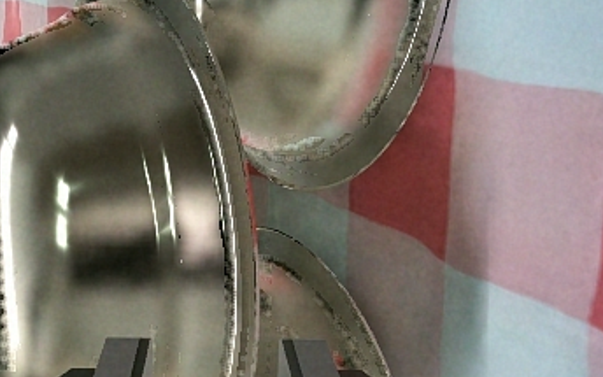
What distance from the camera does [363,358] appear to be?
0.246 metres

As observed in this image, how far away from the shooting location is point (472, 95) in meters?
0.204

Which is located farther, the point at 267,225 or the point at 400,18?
the point at 267,225

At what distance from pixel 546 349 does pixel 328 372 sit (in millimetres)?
66

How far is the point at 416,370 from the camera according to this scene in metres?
0.230

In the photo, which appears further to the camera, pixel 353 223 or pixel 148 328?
pixel 353 223

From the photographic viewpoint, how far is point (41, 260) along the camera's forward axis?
0.644 ft

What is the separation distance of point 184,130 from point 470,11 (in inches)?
2.39

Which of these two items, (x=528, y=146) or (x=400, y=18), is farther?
(x=400, y=18)

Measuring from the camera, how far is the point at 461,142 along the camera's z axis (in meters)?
0.208

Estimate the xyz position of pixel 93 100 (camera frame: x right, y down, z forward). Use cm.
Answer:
(-4.2, -1.8, 20.5)

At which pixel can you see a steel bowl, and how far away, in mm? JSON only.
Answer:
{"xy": [74, 255], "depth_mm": 196}

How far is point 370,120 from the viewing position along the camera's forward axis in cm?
23.3

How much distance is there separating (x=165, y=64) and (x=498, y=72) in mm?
67

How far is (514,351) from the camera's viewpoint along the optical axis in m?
0.200

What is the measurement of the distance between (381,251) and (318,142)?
1.17 inches

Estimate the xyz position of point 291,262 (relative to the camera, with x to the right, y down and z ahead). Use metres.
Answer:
(-0.003, 0.020, 0.272)

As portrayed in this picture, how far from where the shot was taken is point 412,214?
22.8 cm
